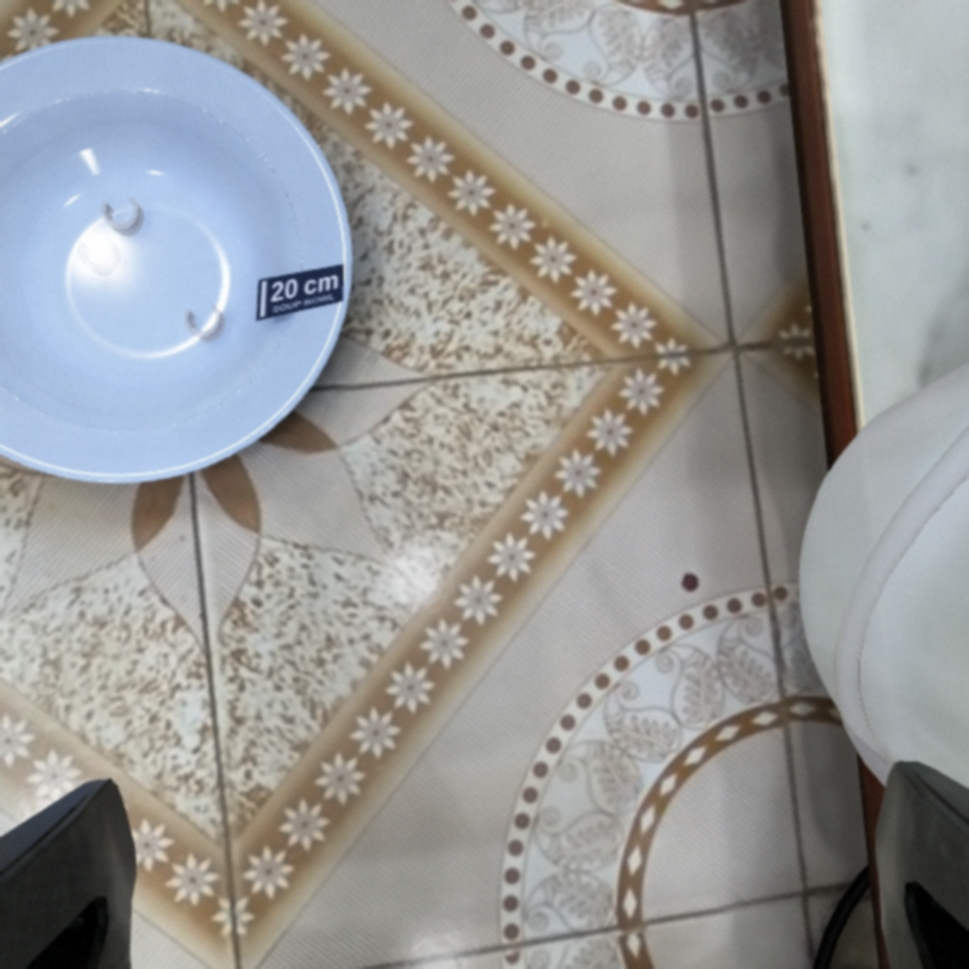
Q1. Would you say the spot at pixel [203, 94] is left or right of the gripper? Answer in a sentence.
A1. From the hand's current position, the spot at pixel [203, 94] is to the left.

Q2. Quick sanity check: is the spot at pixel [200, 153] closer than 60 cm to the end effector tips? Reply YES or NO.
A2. YES

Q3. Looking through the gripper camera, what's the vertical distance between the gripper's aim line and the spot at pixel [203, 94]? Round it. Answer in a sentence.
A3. In the wrist view, the vertical jog that puts the tool tip in line with the spot at pixel [203, 94] is 8 cm up.

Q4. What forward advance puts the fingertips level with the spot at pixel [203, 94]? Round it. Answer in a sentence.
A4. The approach-axis offset between the TCP and the spot at pixel [203, 94] is 35 cm.

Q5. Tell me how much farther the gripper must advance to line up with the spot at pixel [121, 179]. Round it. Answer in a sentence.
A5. The approach depth from the fingertips to the spot at pixel [121, 179] is about 36 cm.

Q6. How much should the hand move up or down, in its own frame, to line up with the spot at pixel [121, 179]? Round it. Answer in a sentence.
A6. The up/down move of the end effector in its own frame that lines it up with the spot at pixel [121, 179] is 4 cm up.

